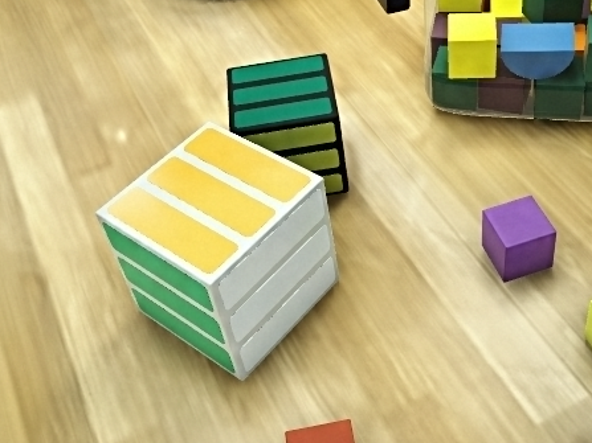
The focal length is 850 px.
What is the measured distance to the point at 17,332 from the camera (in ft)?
1.366

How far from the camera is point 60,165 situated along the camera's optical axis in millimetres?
494

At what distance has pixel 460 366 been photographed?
36.8 centimetres

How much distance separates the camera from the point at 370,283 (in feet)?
1.330

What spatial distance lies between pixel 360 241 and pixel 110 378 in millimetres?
134

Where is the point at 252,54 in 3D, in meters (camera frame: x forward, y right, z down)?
(0.543, -0.028, -0.107)

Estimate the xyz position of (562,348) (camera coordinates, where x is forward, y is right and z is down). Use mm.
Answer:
(366, 116, 55)

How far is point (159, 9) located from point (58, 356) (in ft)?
0.928

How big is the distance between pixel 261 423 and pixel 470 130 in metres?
0.204

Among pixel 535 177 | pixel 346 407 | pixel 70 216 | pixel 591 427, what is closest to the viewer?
pixel 591 427

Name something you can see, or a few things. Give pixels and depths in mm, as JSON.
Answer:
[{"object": "large puzzle cube", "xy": [194, 226], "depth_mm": 350}, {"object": "purple block", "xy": [519, 247], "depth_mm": 378}]

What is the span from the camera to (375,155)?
18.29 inches

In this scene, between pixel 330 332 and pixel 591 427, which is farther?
pixel 330 332

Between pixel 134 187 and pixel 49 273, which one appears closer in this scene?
pixel 134 187

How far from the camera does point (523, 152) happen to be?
450 mm

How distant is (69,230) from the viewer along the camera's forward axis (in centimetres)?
45.8

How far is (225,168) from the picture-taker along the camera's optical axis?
0.371 meters

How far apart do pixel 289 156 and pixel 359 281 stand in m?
0.072
